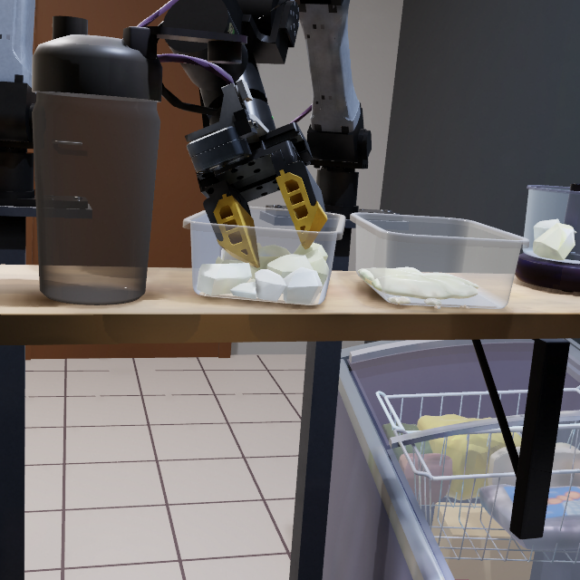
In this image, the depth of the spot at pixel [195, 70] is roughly 26.1 in.
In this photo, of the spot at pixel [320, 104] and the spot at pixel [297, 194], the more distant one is the spot at pixel [320, 104].
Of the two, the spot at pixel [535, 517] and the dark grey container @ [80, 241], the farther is the spot at pixel [535, 517].
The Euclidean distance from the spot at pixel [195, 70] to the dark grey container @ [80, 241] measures 7.8 in.
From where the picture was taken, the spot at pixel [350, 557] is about 58.8 in away.
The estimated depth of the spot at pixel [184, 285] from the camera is 26.3 in.
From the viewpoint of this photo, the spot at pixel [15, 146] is 40.2 in away.
